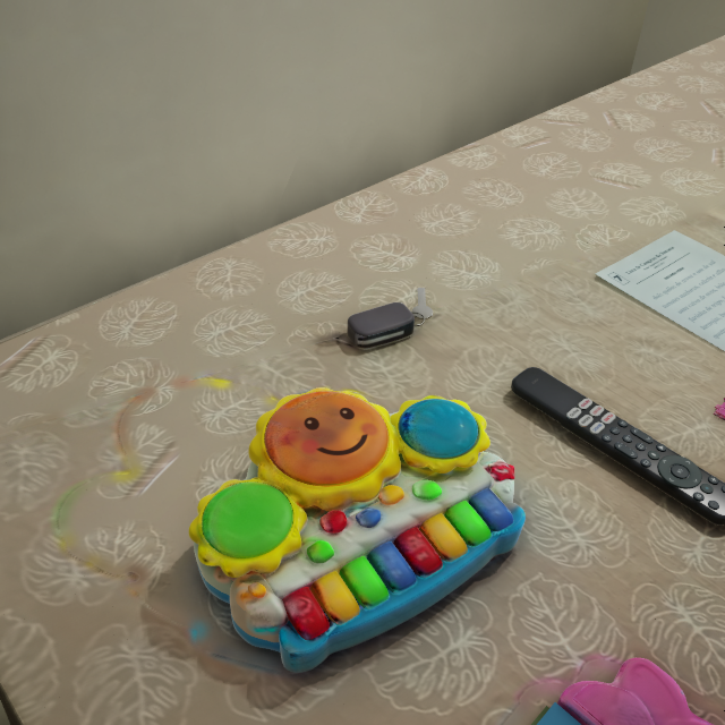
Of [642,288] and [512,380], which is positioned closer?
[512,380]

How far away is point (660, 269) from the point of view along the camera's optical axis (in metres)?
0.840

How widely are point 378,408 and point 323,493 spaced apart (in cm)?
9.4

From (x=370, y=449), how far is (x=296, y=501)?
67mm

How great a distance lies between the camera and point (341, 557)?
0.503 m

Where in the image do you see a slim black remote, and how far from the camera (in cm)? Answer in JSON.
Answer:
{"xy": [631, 442], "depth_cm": 62.5}

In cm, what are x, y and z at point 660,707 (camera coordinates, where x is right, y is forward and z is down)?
(18.3, 45.7, 21.2)

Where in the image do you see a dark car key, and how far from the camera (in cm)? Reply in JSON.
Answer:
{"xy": [384, 325], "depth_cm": 72.8}

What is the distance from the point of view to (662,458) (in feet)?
2.004

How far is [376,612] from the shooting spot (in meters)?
0.487

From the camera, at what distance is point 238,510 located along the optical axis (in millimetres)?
511

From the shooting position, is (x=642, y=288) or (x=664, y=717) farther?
(x=642, y=288)

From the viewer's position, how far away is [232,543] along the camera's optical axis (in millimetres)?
494

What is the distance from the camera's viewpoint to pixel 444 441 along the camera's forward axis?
0.559 meters

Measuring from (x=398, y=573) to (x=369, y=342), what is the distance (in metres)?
0.277

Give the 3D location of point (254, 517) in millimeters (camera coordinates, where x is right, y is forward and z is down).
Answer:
(-74, 507, 105)

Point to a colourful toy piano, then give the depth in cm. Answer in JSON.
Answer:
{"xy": [386, 506], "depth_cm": 53.5}

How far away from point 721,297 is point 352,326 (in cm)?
40.4

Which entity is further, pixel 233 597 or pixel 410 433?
pixel 410 433

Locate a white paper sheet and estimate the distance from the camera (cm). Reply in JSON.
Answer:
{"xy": [676, 287], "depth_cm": 81.4}

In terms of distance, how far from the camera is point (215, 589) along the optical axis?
518 millimetres
